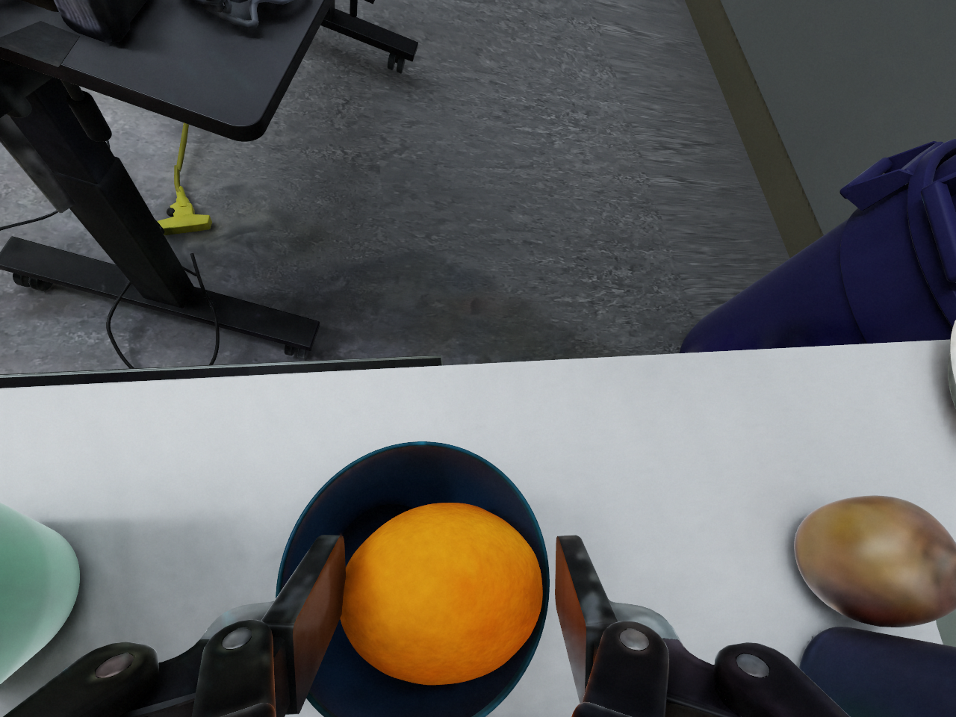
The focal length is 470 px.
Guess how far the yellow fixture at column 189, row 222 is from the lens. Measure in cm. 110.7 centimeters
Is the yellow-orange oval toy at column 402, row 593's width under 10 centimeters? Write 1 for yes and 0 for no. 1
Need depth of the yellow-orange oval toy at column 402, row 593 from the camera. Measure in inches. 4.8 inches
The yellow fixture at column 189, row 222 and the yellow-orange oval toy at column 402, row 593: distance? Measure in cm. 124.6 centimeters
